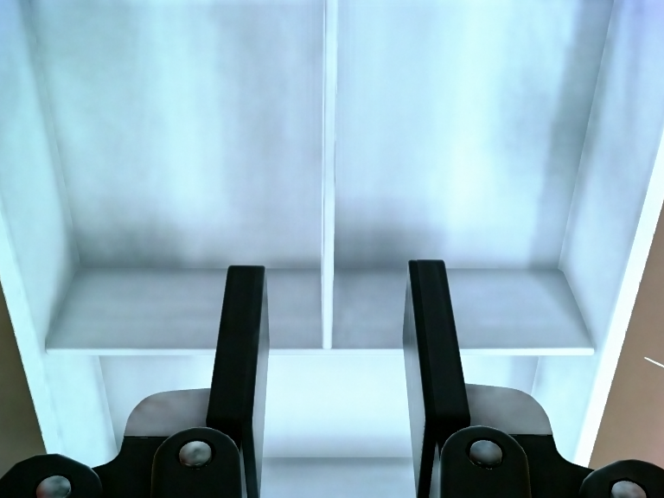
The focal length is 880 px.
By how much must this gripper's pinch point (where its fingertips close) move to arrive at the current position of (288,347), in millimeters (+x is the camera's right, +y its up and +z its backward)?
(-11, -12, -48)

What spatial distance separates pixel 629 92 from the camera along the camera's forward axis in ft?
0.62

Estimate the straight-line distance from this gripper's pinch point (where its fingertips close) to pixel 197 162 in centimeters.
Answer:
7.0

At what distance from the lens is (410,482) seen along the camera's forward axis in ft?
0.90

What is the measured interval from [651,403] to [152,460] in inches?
7.60

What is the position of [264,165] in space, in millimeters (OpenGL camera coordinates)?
(-16, 21, -216)

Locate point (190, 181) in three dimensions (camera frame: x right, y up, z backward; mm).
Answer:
(-35, 17, -218)

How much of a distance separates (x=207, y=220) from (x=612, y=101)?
0.335 ft

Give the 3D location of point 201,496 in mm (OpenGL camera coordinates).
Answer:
(-17, -32, -113)

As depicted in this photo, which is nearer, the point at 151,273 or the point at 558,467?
the point at 558,467

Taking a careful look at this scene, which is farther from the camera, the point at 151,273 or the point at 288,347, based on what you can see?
the point at 151,273

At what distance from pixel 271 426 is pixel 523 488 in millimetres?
165

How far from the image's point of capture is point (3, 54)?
0.592ft

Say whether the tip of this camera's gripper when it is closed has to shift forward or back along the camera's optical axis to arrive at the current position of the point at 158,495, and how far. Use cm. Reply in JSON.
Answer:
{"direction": "back", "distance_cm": 5.0}

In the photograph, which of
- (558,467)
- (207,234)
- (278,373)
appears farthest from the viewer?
(278,373)

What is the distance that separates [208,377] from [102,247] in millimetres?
54

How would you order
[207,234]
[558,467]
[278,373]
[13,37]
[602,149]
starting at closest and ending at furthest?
1. [558,467]
2. [13,37]
3. [602,149]
4. [207,234]
5. [278,373]

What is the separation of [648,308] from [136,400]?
152 mm

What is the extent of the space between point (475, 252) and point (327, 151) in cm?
7.1

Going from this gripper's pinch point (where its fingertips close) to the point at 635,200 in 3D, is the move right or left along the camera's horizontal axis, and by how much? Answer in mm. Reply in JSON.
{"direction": "right", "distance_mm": 64}

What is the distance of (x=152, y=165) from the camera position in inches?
8.49

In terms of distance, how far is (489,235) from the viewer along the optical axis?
23.0 centimetres

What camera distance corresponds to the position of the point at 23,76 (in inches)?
7.55

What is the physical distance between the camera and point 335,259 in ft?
0.77

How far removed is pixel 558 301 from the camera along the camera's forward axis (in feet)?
0.74

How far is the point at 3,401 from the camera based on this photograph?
0.27 m
